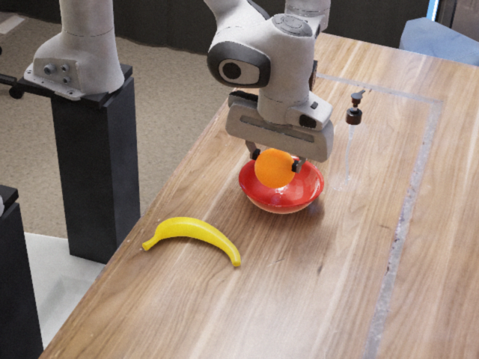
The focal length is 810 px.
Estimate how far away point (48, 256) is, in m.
2.113
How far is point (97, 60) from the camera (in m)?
1.762
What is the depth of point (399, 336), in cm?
132.2
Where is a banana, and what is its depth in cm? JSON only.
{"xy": [200, 232], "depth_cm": 145.0}
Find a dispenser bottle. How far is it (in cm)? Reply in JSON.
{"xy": [347, 168], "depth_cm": 156.8}
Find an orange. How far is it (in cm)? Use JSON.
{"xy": [278, 161], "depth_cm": 149.0}
